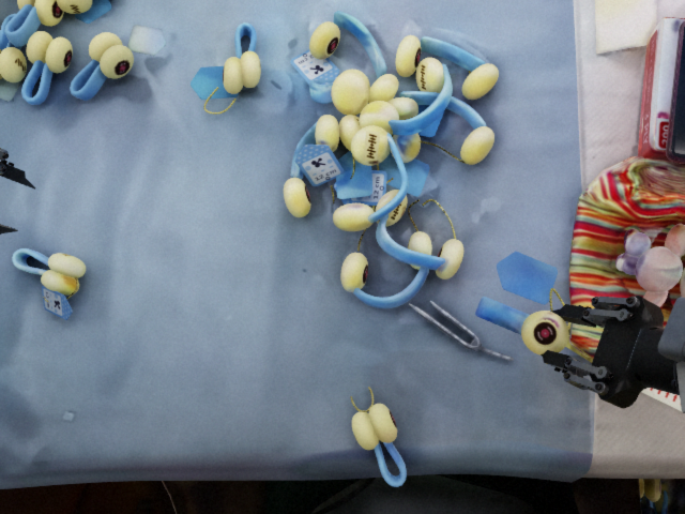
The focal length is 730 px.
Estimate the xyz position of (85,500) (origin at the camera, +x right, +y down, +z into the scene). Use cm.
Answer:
(-53.0, 50.1, 149.4)

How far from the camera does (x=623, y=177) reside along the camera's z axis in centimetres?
80.5

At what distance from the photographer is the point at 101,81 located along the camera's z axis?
891mm

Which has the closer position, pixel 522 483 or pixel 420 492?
pixel 420 492

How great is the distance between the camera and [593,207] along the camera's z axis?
0.816 metres

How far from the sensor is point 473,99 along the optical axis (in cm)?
84.9

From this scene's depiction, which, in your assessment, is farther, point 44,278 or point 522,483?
point 522,483

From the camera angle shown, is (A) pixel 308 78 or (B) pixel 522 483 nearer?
(A) pixel 308 78

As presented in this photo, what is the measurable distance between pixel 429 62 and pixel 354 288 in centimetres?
27.5

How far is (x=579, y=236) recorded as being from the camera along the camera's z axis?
81.8cm

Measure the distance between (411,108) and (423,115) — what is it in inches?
1.20

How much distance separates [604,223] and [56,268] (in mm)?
622

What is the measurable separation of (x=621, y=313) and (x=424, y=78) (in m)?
0.371

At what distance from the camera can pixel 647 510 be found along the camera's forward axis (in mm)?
1087

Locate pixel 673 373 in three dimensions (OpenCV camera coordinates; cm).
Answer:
(24.7, 8.7, 54.2)

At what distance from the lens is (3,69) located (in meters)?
0.877

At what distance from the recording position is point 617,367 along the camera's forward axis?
1.971 ft

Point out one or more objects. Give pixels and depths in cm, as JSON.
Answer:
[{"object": "yellow blue accessory", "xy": [543, 328], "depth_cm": 67.9}, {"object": "pale yellow plush toy", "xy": [448, 253], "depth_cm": 79.2}]
